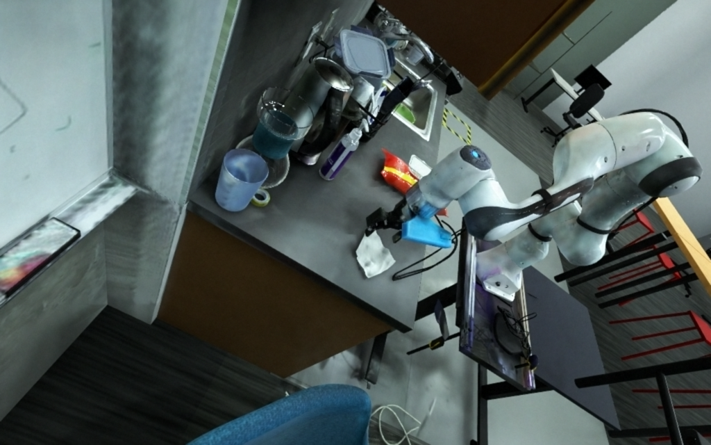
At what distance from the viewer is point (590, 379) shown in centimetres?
108.6

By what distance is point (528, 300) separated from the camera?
1.348m

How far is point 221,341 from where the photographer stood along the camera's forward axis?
126.3 centimetres

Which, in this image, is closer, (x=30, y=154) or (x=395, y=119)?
(x=30, y=154)

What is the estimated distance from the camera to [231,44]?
40.6cm

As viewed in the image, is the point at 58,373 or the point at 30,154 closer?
the point at 30,154

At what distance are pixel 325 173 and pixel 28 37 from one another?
2.037 feet

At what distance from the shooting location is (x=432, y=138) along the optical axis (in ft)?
4.697

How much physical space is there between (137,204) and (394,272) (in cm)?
63.2

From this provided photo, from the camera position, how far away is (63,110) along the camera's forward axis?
1.399 ft

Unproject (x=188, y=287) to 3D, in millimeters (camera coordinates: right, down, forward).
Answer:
(-522, 203, 989)

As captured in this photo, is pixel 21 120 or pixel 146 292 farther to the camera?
pixel 146 292

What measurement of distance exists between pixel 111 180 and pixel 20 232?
175 millimetres

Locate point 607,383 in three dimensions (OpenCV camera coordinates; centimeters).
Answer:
(83.6, 53.4, 105.1)

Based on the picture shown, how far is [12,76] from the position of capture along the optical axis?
1.105ft

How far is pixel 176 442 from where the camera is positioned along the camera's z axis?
3.620ft

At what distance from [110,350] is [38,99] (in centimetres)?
109.1
